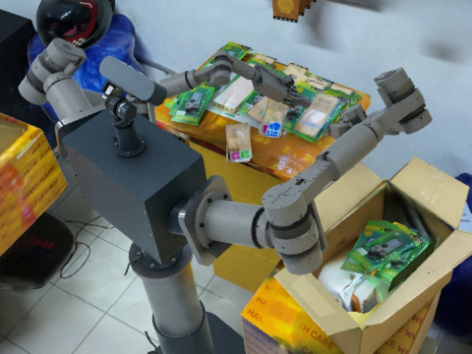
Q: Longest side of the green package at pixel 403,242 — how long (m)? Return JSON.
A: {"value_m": 0.19}
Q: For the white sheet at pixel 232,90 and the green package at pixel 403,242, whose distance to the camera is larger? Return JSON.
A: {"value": "white sheet"}
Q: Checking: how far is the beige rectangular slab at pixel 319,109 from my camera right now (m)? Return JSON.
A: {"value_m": 2.05}
